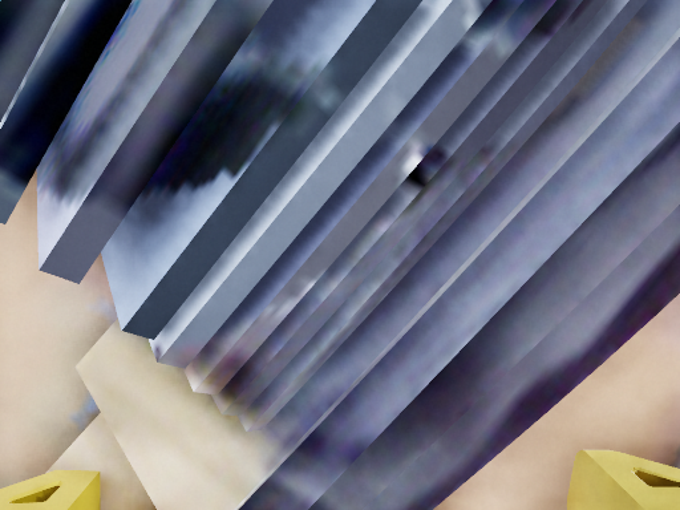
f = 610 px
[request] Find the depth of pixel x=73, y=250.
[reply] 2.1 inches.
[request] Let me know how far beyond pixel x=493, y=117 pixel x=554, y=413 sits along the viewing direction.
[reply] 1.9 inches.
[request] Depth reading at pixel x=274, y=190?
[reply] 2.3 inches.
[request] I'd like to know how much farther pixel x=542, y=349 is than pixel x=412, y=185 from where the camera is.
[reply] 1.2 inches.
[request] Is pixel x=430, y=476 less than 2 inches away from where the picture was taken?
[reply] No.
